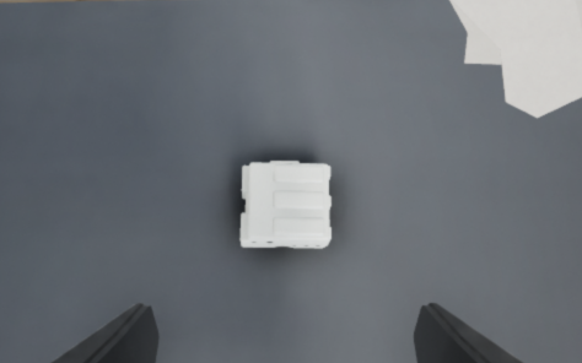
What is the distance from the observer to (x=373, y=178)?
7.37 inches

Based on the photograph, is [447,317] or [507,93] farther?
[507,93]

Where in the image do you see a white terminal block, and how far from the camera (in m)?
(287,189), 0.172 m

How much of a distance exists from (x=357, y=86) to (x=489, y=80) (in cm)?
4.3

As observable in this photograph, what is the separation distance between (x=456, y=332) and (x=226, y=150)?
0.110m

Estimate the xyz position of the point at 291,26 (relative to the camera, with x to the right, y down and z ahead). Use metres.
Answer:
(0.000, -0.052, 0.203)

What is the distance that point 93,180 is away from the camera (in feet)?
0.600

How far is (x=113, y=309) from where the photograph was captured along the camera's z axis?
17.1cm

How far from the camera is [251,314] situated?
173 millimetres

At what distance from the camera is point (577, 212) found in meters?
0.187

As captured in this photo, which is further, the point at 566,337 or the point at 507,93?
the point at 507,93

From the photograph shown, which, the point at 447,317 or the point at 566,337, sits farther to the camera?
the point at 566,337

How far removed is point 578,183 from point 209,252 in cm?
11.5

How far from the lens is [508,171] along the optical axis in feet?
0.623

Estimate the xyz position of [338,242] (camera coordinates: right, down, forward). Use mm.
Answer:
(14, 18, 180)

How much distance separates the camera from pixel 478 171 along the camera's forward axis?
19.0cm

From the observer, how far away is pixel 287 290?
175 millimetres

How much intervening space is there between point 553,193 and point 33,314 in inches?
6.19
